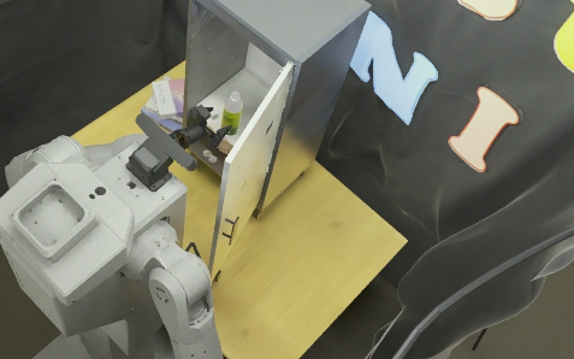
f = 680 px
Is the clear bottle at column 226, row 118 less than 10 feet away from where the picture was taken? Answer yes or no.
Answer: yes
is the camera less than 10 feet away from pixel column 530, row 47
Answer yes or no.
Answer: yes
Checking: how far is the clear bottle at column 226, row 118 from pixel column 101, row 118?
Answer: 2.2 feet
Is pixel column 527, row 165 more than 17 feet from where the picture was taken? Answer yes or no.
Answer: no
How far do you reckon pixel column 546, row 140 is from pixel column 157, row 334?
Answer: 5.4 feet
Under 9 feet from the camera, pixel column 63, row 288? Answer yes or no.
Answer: yes
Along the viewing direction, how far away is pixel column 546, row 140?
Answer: 6.8 feet
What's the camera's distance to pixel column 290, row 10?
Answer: 5.9 feet
